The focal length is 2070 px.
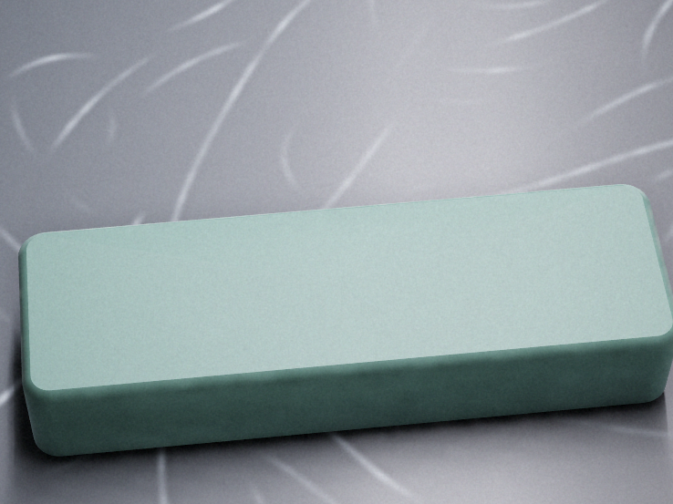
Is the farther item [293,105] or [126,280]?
[293,105]

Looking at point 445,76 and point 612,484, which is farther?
point 445,76

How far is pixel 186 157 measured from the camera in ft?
1.634

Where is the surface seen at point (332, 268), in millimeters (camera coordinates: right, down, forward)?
(-1, 4, 447)

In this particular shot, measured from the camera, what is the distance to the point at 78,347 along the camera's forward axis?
0.435 metres

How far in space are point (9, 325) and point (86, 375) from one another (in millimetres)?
45

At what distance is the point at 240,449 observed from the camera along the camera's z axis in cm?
45.2

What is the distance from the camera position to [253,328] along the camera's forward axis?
17.25 inches

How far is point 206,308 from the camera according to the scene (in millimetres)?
441

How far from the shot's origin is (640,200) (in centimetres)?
45.9

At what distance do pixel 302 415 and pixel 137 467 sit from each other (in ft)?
0.124

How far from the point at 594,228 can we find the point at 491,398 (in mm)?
44

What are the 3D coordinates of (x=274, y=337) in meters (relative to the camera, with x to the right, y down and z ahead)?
(-0.013, 0.018, 0.437)

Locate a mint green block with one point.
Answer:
(129,331)

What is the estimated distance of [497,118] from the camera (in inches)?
19.93

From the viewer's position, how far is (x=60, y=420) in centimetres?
43.5

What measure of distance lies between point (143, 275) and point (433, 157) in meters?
0.088

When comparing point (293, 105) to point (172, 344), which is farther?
point (293, 105)
